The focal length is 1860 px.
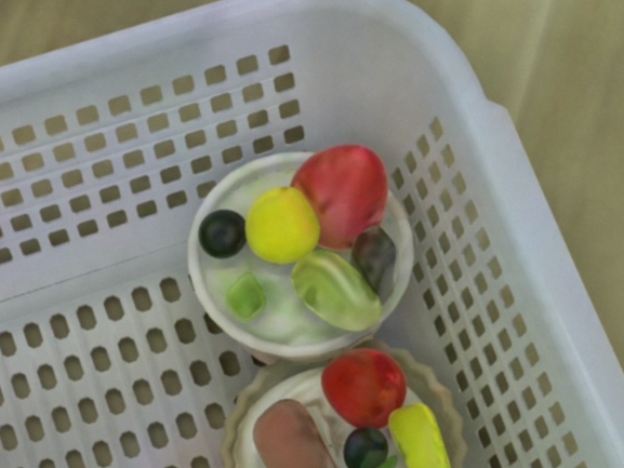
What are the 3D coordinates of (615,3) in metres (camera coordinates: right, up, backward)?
(0.111, 0.084, -0.682)

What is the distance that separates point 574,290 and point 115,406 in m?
0.17

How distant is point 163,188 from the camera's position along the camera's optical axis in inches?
23.80

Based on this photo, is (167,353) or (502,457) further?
(167,353)

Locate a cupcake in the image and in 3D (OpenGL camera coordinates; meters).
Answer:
[265,229], at (-0.014, 0.001, -0.564)

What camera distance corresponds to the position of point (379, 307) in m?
0.56

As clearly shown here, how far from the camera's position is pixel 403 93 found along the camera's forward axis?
580 millimetres

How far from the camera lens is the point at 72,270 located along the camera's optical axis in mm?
620

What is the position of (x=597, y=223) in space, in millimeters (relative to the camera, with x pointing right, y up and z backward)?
(100, 4, -651)

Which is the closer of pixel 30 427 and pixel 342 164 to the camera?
pixel 342 164

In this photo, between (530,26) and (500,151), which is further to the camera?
(530,26)

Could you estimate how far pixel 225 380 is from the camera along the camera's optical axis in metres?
0.62

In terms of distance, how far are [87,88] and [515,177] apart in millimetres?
131

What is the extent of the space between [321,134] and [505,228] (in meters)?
0.09

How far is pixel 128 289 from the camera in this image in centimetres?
63.3

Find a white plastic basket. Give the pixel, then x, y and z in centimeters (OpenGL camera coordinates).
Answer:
[352, 83], at (1.3, 4.8, -59.0)

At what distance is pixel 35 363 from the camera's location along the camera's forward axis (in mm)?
624

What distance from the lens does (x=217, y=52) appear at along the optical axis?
0.57 metres

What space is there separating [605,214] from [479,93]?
11.7 cm
